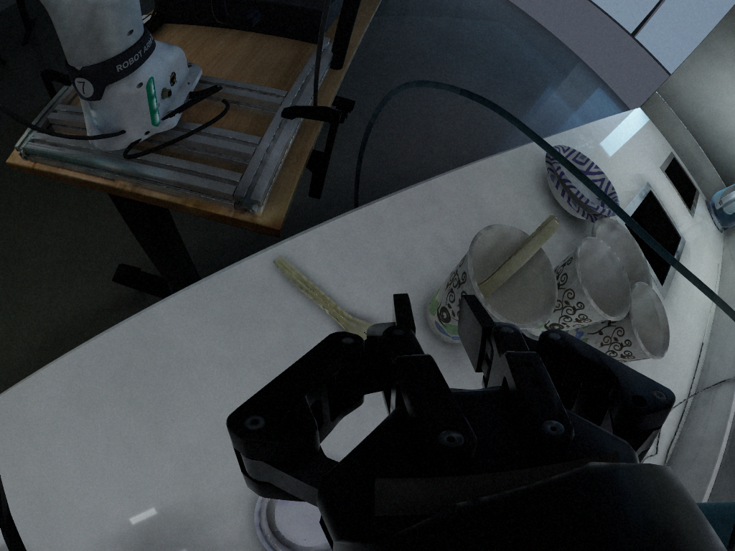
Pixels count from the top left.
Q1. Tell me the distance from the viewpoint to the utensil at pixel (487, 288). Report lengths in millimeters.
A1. It's 303 millimeters away.

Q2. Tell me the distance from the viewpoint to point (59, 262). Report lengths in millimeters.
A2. It's 1016 millimeters away.

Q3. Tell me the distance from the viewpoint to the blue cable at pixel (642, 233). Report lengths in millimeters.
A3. It's 260 millimeters away.

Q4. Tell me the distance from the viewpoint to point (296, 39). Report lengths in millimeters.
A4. It's 647 millimeters away.

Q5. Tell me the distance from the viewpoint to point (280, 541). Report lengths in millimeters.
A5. It's 228 millimeters away.

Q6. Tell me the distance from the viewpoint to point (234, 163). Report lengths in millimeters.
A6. It's 474 millimeters away.

